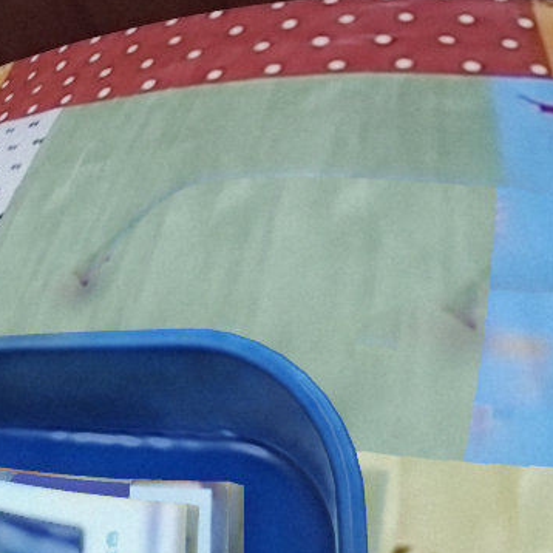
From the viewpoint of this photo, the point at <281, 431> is fourteen centimetres away.
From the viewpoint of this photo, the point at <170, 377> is fourteen centimetres away.
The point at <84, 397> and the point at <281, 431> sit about seven centimetres from each other.
